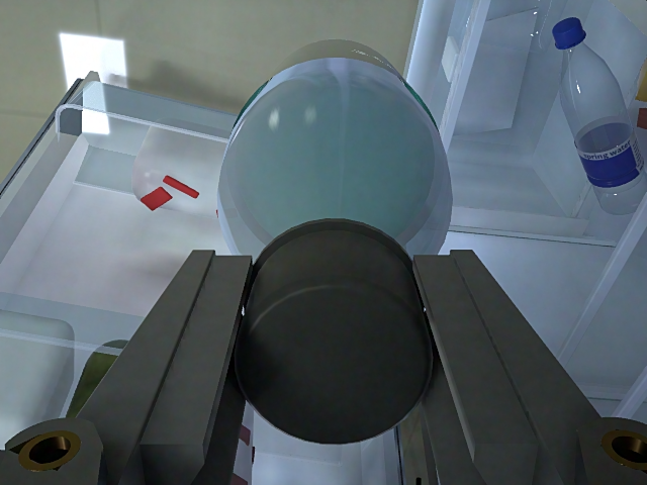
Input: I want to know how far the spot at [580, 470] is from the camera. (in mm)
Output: Approximately 63 millimetres
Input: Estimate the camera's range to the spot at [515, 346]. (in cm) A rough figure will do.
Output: Approximately 9 centimetres
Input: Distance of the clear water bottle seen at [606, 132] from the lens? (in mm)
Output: Approximately 759 millimetres
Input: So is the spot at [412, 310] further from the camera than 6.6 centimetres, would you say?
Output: Yes
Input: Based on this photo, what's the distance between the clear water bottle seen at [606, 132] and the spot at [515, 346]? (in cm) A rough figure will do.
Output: Approximately 76 centimetres
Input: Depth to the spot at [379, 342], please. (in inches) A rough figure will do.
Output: Approximately 4 inches
